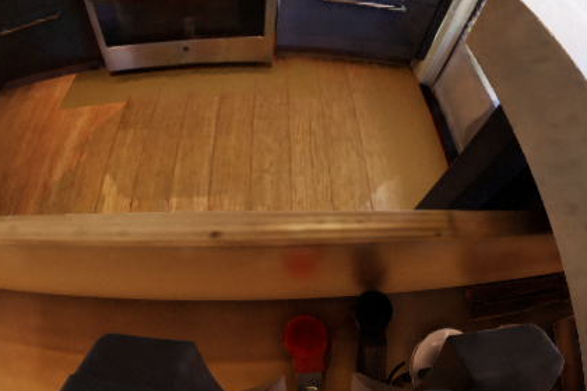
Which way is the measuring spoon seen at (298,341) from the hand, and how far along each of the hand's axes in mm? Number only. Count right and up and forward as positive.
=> [-10, 4, 24]
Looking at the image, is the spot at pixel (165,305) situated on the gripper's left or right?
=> left
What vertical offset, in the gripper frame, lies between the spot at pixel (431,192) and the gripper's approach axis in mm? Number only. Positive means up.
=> 70
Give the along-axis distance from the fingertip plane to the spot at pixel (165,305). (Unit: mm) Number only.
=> 31
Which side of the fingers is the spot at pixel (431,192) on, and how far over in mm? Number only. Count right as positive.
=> 70
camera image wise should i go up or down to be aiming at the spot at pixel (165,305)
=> up
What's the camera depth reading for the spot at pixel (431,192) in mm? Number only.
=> 192
